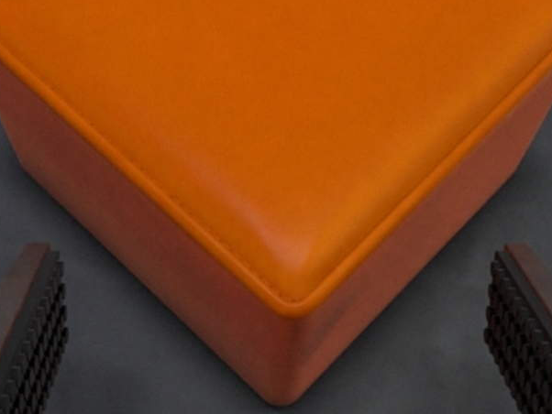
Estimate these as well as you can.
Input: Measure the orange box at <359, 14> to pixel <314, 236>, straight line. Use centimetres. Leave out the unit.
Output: 5.0
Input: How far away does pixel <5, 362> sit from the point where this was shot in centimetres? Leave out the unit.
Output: 14.3
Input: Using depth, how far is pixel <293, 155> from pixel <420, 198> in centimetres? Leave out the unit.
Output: 2.6
